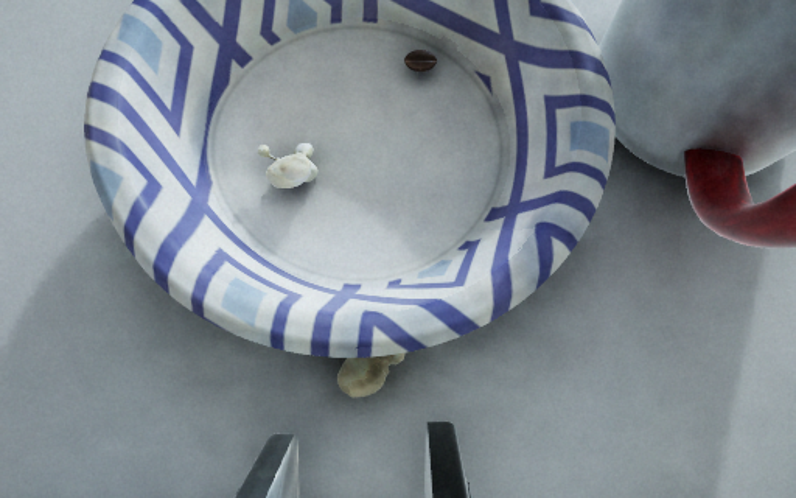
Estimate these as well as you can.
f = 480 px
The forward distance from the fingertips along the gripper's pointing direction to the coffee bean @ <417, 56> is 68 millimeters.
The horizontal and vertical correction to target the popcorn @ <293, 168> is 25 millimeters left and 74 millimeters up.
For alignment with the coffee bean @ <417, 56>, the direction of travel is right.
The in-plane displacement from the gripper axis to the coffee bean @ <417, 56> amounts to 16 millimeters right and 115 millimeters up.
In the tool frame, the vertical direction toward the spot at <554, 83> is up.
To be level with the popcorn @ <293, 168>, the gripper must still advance 42 millimeters.
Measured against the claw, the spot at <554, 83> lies right.
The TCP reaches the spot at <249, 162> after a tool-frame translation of 44 millimeters left, 77 millimeters up and 57 millimeters forward.
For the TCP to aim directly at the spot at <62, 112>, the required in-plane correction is 115 millimeters left and 96 millimeters up.
